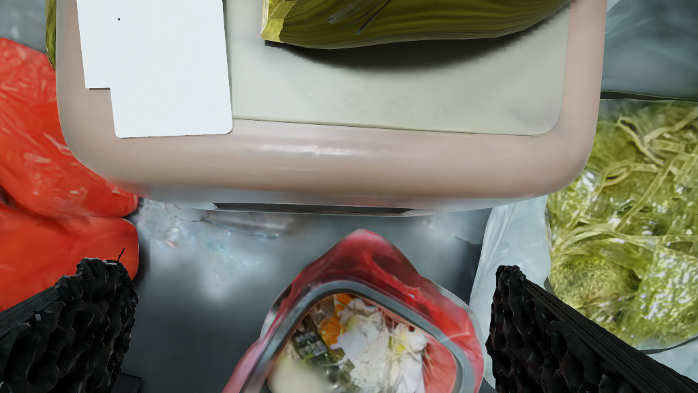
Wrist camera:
Centering the tool tip on point x=498, y=23 calls for a sideways translation of 6.9 cm to the right.
With respect to the gripper tips, the lateral displacement of point x=399, y=159 is 3.5 cm to the right.
Point x=165, y=195 lies to the gripper's left.
Looking through the camera, point x=165, y=195 is about 29.1 cm away.
The along-axis distance from the fingertips to point x=498, y=23 works out to 11.9 cm.
For the fingertips to be even with point x=399, y=159, the arm must advance 13.0 cm.
